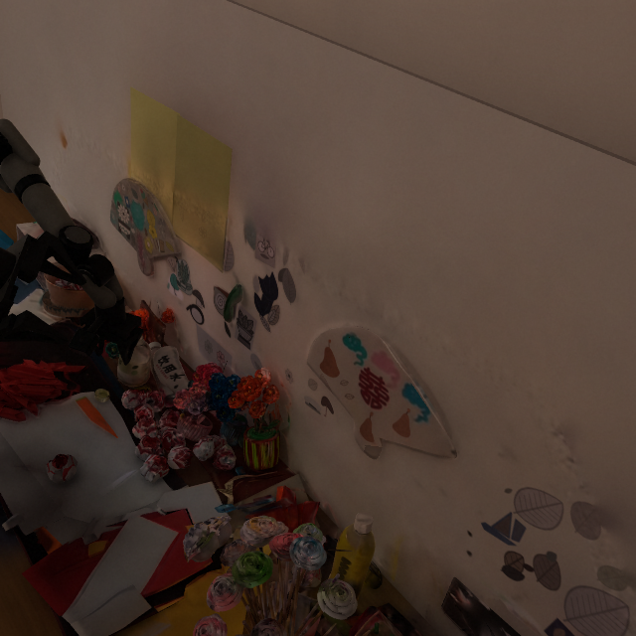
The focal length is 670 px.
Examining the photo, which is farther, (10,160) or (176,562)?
(10,160)

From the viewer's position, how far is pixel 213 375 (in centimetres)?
140.3

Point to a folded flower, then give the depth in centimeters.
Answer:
(157, 471), 127.6 centimeters

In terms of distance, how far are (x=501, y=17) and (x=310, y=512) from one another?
0.912m

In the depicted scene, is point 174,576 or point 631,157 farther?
point 174,576

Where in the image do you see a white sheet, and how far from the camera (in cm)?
(121, 487), 127.1 cm

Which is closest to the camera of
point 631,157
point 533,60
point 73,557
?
point 631,157

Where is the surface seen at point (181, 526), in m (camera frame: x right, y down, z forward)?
(-0.247, 0.376, 1.214)

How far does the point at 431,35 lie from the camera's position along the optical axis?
0.852 m

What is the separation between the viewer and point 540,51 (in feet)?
2.452

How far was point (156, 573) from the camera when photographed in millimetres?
1140

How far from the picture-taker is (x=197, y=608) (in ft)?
3.706

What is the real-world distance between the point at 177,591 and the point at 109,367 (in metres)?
0.628

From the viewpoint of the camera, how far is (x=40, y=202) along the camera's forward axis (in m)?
1.267

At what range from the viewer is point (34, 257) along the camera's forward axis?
2.707 feet

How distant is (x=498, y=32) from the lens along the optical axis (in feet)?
2.559

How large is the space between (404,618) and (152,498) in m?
0.505

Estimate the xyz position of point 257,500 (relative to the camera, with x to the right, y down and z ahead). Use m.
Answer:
(-0.113, 0.342, 1.262)

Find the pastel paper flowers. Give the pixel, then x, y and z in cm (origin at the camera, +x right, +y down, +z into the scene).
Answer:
(239, 559), at (-10.5, 32.6, 90.6)

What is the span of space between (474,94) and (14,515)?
1.016 metres
